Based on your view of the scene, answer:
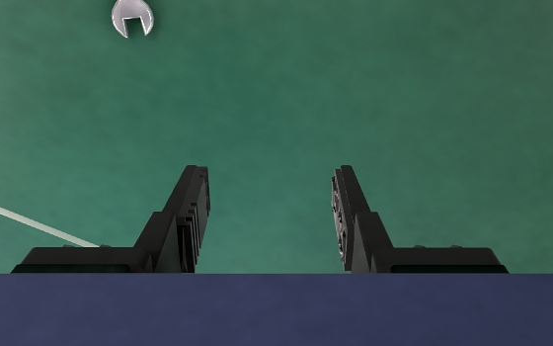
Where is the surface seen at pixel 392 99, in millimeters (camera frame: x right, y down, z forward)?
(52, -33, 231)

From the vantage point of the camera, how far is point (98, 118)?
23.4 cm

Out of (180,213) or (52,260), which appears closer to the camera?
(52,260)

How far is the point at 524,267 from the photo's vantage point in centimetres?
27.3

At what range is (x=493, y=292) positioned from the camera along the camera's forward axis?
90mm

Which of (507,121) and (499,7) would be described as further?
(507,121)

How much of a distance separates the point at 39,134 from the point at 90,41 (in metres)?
0.052

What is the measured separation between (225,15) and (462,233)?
0.160m

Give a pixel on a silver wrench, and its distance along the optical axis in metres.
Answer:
[136, 8], 0.208 metres

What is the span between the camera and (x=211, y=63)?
8.79 inches

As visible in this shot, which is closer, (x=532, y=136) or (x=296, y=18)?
(x=296, y=18)

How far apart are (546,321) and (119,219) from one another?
213mm

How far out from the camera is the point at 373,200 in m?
0.254

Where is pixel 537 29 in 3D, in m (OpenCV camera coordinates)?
(0.112, -0.061, 0.218)

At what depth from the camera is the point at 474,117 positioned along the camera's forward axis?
235 mm

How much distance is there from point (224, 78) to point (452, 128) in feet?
0.352

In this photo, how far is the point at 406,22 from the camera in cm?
21.6

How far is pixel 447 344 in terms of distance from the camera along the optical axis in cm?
7.9
